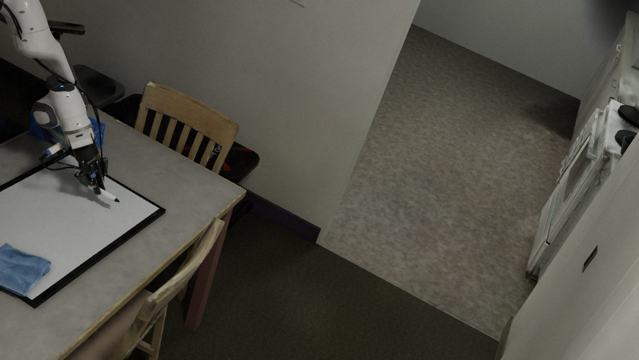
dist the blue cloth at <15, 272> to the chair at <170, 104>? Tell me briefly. roughly 1.01 m
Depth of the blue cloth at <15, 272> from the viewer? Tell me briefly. 1.89 m from the camera.
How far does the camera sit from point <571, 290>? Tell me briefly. 2.50 m or so.
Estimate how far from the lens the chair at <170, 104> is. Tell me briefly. That's 2.70 m.
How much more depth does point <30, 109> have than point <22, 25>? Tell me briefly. 1.88 m, approximately.
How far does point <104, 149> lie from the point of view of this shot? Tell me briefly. 2.50 m from the camera.
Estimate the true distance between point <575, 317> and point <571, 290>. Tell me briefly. Close to 0.27 m.
